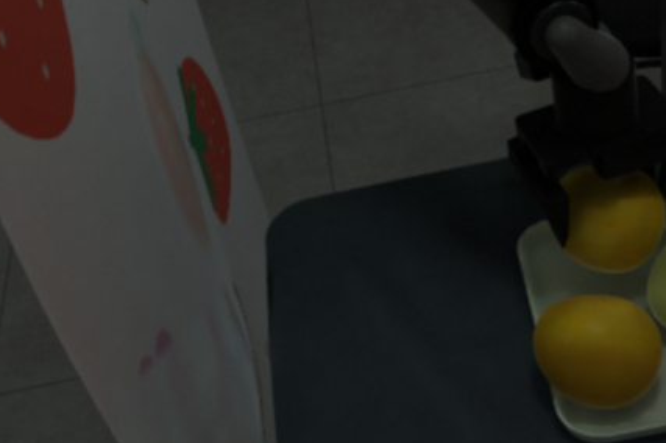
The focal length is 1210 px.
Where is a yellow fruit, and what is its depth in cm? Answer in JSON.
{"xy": [579, 359], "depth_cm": 80.1}
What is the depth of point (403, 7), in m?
2.629
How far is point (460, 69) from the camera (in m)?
2.430
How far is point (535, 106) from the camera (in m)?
2.307
